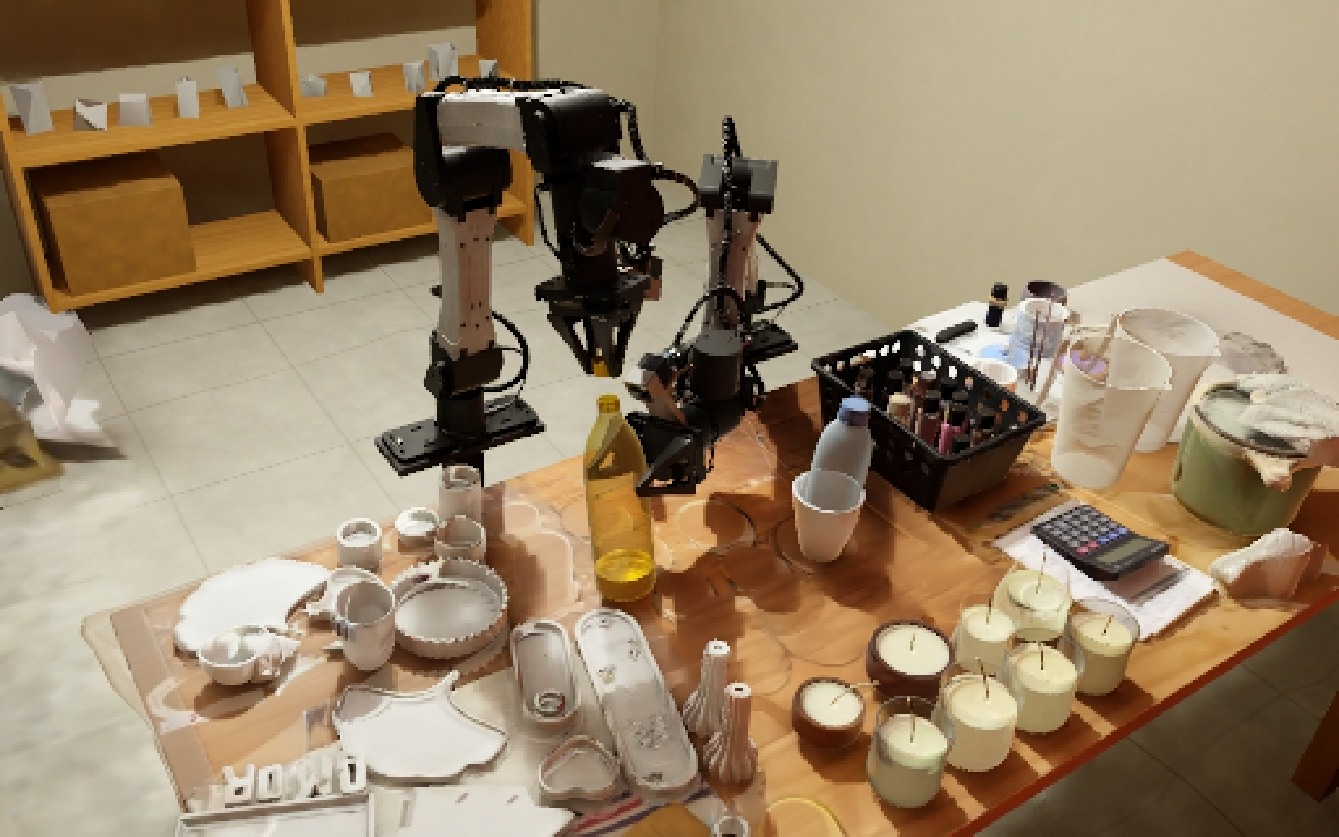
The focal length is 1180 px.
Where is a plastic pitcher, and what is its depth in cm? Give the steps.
Location: (1102, 393)
Edge pixels: (1055, 470), (1130, 340)
Span in pixels = √((1130 − 1055)² + (470 − 340)²) = 150 px
Physical span ≈ 19.3 cm
Distance = focal length × physical span / span in pixels = 1180 × 19.3 / 150 = 151.8 cm
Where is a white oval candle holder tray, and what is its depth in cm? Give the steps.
Location: (545, 655)
Edge pixels: (517, 680), (575, 669)
Span in pixels = √((575 − 517)² + (680 − 669)²) = 59 px
Physical span ≈ 5.9 cm
Distance = focal length × physical span / span in pixels = 1180 × 5.9 / 59 = 118.0 cm
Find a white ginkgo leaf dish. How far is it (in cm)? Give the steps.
Location: (372, 728)
Edge pixels: (340, 742), (485, 720)
Span in pixels = √((485 − 340)² + (742 − 720)²) = 147 px
Physical span ≈ 13.8 cm
Distance = focal length × physical span / span in pixels = 1180 × 13.8 / 147 = 110.8 cm
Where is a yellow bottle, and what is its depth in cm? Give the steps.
Location: (626, 540)
Edge pixels: (606, 395), (628, 601)
Span in pixels = √((628 − 606)² + (601 − 395)²) = 207 px
Physical span ≈ 23.3 cm
Distance = focal length × physical span / span in pixels = 1180 × 23.3 / 207 = 132.8 cm
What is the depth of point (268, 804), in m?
1.049
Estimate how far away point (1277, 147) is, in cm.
240.6
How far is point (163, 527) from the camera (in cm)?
260.8
